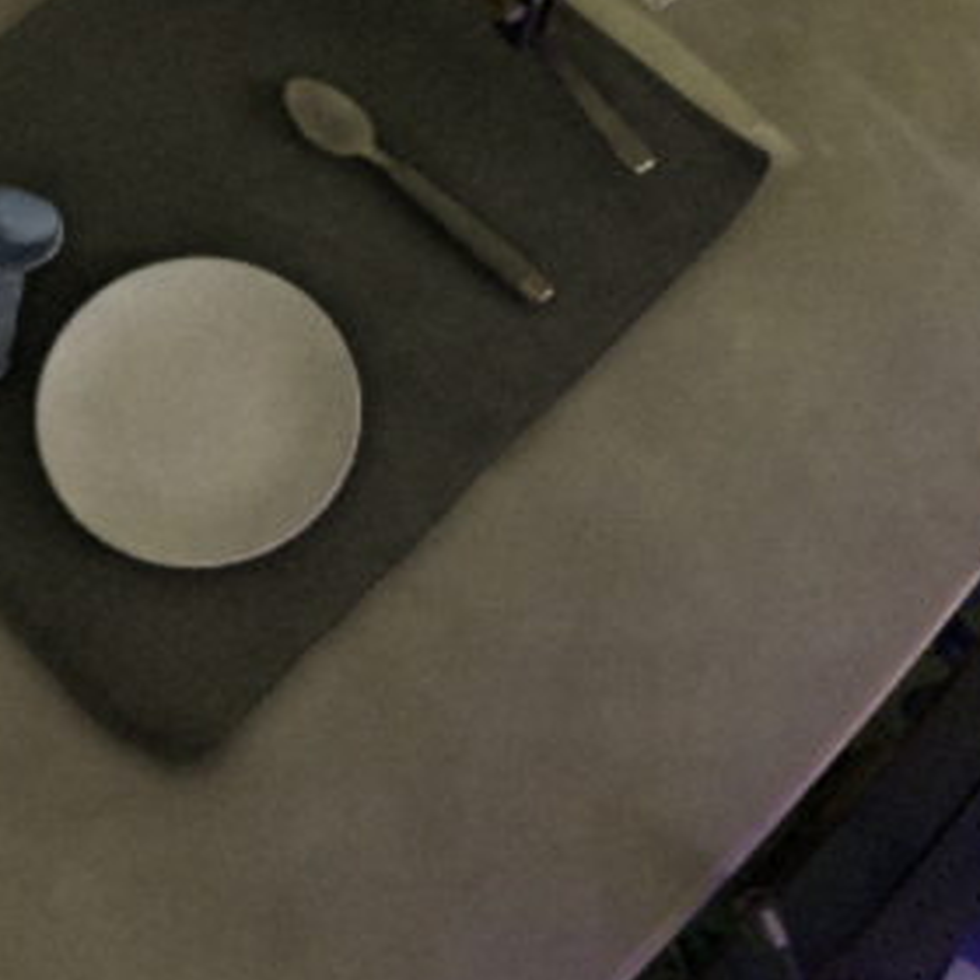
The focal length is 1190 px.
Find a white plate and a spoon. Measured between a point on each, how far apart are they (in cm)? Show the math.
White plate: at (208, 369), depth ≈ 52.1 cm
Spoon: at (341, 134), depth ≈ 56.2 cm
Offset in the image plane ≈ 13.1 cm
Depth offset = 56.2 − 52.1 = 4.1 cm
Distance = √(offset in the image plane² + depth offset²) = √(13.1² + 4.1²) = 13.7 cm
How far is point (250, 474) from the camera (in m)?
0.510
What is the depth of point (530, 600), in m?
0.518
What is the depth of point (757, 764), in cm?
51.0
